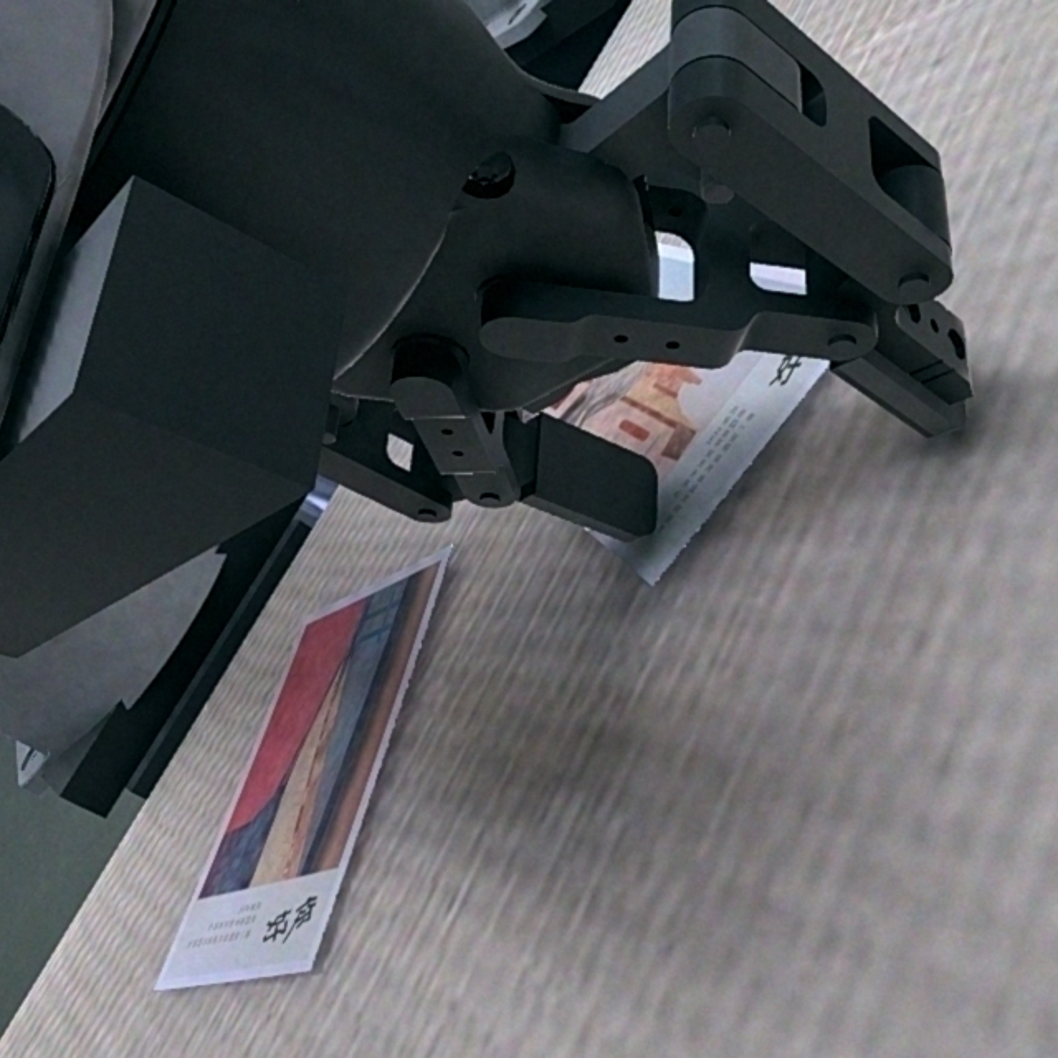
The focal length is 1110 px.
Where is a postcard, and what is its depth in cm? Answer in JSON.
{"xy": [381, 637], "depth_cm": 36.7}
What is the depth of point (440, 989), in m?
0.248
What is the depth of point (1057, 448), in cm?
20.6
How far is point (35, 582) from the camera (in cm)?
14.4
